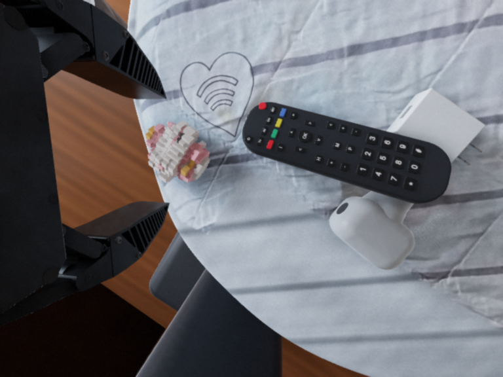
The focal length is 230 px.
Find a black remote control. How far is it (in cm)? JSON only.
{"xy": [304, 149], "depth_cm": 16.8}
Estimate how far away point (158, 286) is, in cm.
75.9
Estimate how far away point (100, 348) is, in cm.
86.8
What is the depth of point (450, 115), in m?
0.161
